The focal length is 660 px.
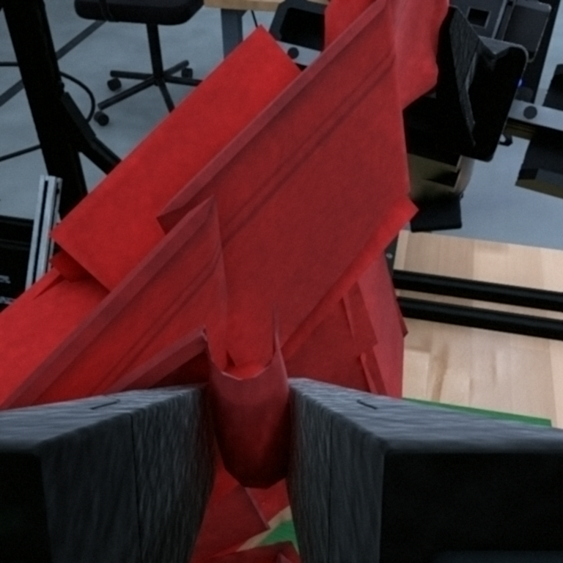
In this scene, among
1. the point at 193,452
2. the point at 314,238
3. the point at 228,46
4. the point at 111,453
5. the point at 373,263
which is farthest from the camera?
the point at 228,46

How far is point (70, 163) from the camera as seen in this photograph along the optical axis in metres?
0.816

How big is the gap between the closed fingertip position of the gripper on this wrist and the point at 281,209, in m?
0.058

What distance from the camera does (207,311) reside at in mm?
152

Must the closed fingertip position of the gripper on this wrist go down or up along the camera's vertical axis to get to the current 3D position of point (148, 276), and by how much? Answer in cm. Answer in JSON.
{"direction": "up", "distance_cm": 2.2}

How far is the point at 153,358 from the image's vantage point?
0.100 m

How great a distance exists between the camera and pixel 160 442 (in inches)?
3.23

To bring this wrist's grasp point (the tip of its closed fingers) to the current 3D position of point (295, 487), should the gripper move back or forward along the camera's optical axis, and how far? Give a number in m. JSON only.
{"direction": "back", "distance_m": 0.025}

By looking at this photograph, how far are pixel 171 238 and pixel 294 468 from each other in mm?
49

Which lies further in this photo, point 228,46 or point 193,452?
point 228,46

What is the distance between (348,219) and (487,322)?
675 millimetres

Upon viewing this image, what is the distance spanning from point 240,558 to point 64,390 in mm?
215

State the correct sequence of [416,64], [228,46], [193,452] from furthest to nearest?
[228,46] → [416,64] → [193,452]

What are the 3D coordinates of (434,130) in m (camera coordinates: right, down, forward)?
(0.079, -0.078, 0.342)

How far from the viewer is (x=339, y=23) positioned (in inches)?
7.19

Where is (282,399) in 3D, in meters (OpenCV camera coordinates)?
(0.000, 0.018, 0.100)

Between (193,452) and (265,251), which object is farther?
(265,251)

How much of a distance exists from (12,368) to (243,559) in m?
0.164

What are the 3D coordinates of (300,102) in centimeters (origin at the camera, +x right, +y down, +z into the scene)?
(0.5, -4.3, 15.7)

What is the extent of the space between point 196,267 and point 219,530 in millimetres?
186

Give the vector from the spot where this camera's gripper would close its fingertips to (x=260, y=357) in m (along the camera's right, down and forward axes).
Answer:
(-0.001, 0.000, 0.062)

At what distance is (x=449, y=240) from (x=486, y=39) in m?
0.674

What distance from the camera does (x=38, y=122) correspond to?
0.788m

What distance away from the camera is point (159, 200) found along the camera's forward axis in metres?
0.191

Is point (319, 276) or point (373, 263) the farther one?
point (373, 263)

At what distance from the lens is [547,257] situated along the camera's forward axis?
3.099 ft

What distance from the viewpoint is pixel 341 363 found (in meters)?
0.311
